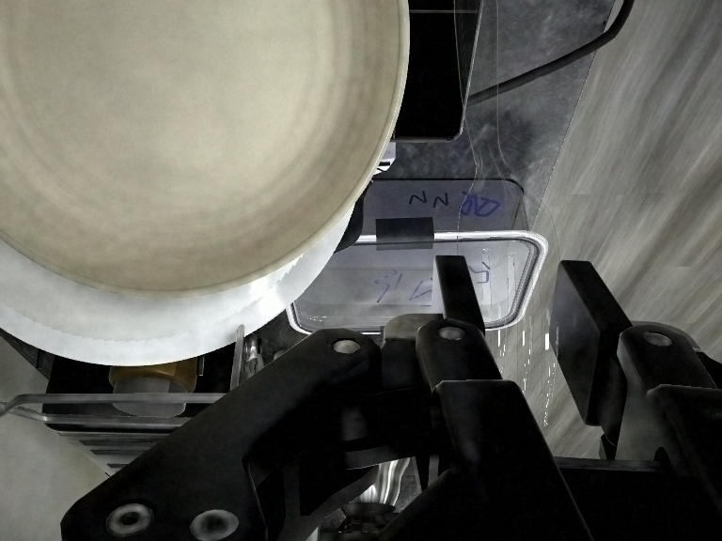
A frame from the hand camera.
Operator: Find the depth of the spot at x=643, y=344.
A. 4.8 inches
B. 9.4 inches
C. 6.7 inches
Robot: A
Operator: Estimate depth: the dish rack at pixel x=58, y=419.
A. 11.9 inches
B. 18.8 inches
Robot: A
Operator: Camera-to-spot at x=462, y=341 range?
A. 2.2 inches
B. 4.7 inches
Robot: B
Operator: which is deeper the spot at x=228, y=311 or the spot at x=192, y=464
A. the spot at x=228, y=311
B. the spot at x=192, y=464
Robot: A
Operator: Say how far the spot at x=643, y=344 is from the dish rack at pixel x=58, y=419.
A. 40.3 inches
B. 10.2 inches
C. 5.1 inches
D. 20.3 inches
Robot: B
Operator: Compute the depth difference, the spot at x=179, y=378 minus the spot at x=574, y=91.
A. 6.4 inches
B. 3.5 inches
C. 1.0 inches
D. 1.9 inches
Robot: A
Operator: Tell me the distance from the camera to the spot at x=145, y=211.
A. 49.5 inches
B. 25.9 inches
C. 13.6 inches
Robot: C
